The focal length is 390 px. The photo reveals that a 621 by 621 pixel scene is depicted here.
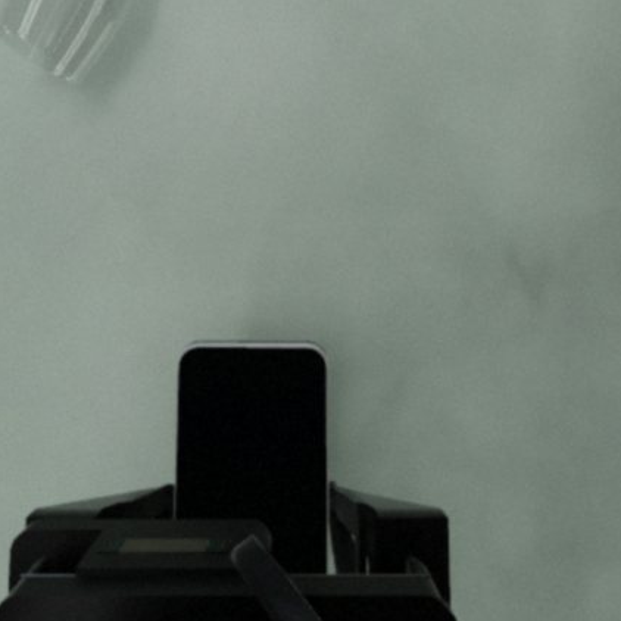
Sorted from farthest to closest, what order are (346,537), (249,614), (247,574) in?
1. (346,537)
2. (249,614)
3. (247,574)

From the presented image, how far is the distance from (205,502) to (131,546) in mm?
85

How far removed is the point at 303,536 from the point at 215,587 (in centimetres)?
10.2

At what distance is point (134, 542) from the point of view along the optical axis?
0.11 m

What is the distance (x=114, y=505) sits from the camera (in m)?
0.13

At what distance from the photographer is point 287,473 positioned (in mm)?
188

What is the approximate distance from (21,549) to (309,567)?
0.12m

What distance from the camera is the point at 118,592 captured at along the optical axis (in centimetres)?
9.4

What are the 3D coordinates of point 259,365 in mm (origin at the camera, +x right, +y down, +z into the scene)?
(-25, 27, 185)

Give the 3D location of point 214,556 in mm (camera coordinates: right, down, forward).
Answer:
(-25, 62, 104)

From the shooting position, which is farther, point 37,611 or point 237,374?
point 237,374

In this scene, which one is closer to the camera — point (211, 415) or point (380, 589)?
point (380, 589)

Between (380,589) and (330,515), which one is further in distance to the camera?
(330,515)

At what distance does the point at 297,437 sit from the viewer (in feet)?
0.62

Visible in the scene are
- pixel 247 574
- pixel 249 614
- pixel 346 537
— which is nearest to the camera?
pixel 247 574

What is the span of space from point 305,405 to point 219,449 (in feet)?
0.14

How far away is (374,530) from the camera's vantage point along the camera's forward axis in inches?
5.07

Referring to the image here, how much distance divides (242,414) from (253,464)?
0.89 inches

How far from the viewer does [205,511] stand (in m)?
0.19

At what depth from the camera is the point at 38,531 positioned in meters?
0.11

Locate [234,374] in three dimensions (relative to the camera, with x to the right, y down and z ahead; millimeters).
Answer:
(-36, 31, 184)

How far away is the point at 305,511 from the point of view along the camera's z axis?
190 millimetres

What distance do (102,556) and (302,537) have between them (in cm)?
10.8
